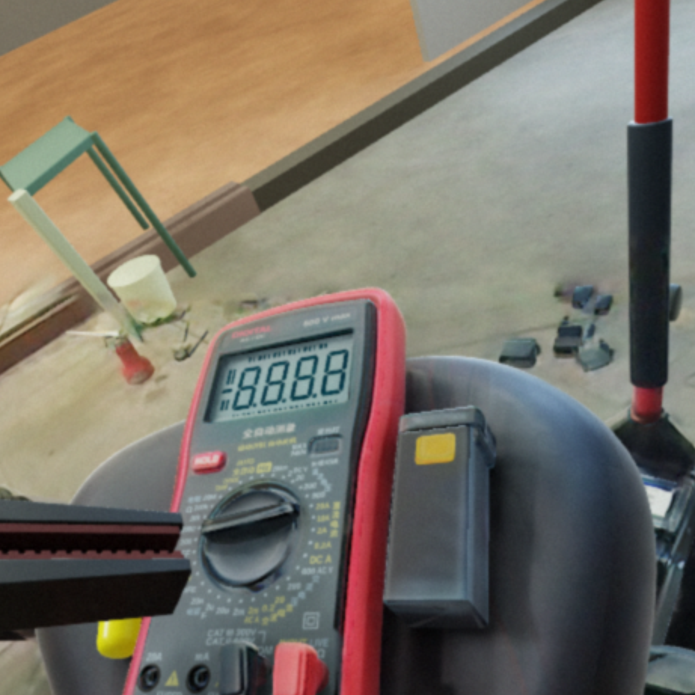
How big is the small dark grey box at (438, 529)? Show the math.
Real span ~ 7.2 cm
Endpoints: (434, 628), (444, 410)
Span in the image = sqrt((444 - 434)**2 + (628 - 410)**2) = 218 px
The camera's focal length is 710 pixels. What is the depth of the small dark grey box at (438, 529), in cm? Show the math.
Depth = focal length * real span / span in the image = 710 * 7.2 / 218 = 23.4 cm
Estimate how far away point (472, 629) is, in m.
0.224
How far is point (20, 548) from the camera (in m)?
0.199
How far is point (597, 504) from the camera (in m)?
0.237
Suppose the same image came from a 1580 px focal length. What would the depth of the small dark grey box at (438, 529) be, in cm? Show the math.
Depth = focal length * real span / span in the image = 1580 * 7.2 / 218 = 52.2 cm
